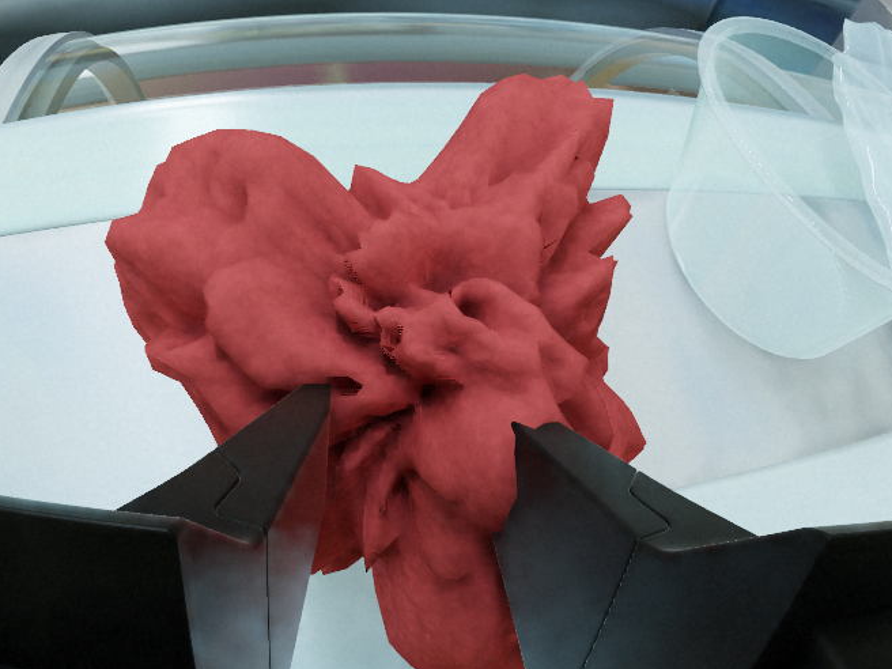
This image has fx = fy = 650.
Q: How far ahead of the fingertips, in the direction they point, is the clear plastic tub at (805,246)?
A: 0.075 meters
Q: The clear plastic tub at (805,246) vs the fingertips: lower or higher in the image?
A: higher
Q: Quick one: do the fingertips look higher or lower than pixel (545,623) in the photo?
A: higher
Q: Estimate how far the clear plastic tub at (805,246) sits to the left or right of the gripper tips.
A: 0.138 meters right
